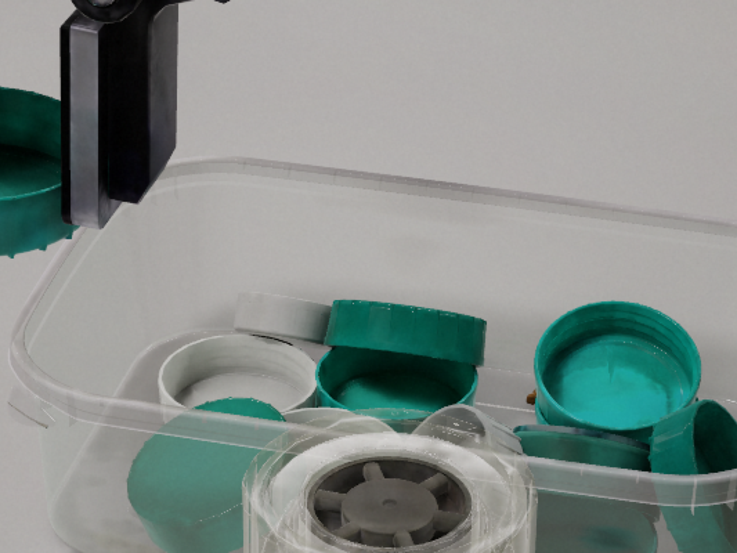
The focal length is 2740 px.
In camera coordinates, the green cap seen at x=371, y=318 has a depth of 0.674 m.
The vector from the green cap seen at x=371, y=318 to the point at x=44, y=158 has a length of 0.212 m.
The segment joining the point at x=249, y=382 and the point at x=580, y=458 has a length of 0.114 m.
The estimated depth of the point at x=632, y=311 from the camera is 0.681 m.
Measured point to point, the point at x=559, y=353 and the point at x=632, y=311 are 0.021 m apart.
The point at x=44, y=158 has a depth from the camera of 0.473 m.
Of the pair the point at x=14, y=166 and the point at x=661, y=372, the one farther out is the point at x=661, y=372.
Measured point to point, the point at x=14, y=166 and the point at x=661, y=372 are 0.252 m apart.
